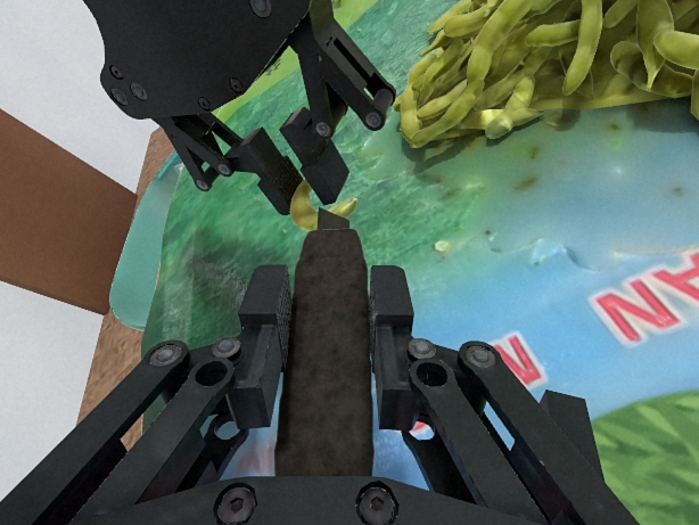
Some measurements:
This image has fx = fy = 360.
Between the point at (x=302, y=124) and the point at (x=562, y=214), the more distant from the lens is the point at (x=562, y=214).
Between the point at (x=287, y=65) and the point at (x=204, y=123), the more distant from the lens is the point at (x=287, y=65).
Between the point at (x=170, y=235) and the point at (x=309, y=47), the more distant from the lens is the point at (x=170, y=235).
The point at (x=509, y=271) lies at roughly 163 millimetres from the camera.
